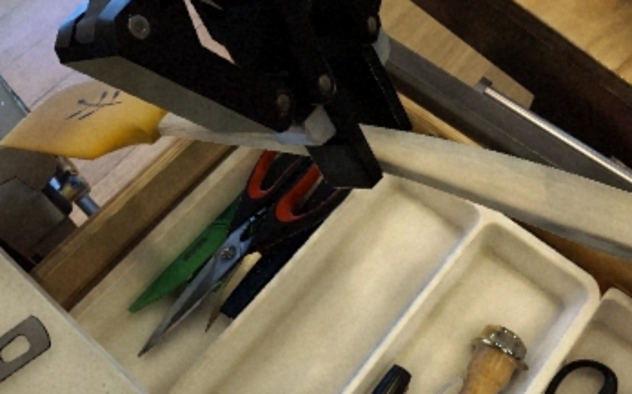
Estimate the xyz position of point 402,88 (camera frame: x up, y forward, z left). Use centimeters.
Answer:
(8.4, 49.3, -6.6)

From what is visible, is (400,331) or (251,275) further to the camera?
(251,275)

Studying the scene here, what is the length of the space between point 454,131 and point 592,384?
0.211 meters

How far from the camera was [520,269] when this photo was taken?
1.687 feet

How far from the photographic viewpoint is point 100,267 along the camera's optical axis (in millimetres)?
494

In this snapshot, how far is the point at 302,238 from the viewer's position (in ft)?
1.678

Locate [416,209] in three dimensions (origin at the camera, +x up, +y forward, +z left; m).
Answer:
(-0.010, 0.549, -0.085)

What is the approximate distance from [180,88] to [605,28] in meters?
0.386

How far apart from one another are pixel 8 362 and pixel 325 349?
0.228 metres

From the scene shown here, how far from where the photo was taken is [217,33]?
0.194 m

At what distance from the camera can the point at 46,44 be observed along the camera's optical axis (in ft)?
5.284

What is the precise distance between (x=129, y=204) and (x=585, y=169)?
317 mm

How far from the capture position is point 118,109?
0.298m

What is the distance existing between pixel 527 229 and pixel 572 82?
0.381 feet

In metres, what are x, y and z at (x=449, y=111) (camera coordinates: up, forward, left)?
(0.063, 0.473, -0.098)

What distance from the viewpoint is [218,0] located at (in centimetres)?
17.6

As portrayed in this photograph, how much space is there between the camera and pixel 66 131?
30.8cm

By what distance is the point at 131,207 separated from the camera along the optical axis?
1.568 ft

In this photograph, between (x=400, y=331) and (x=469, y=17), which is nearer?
(x=400, y=331)

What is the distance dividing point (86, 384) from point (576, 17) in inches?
15.42
